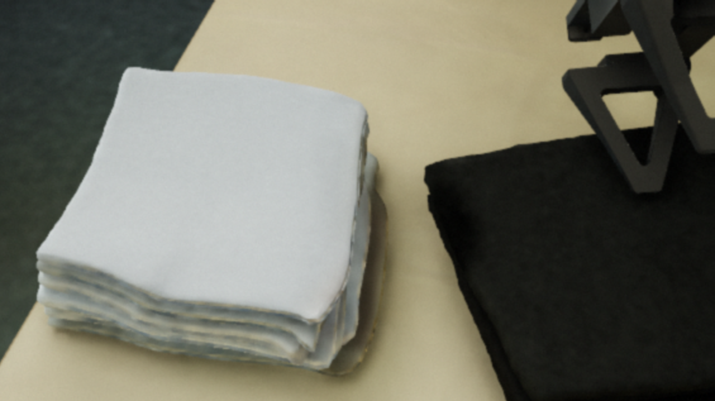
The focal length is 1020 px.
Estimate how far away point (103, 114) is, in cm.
176.6
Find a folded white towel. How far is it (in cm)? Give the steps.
Pixel: (230, 215)
Endpoints: (87, 172), (356, 211)
Size in pixels = √((356 − 87)² + (211 − 172)²) = 272 px
Actual size ≈ 14.9 cm
Distance = focal length × actual size / size in pixels = 1020 × 14.9 / 272 = 55.9 cm
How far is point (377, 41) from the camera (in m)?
0.712
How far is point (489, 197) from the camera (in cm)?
55.9
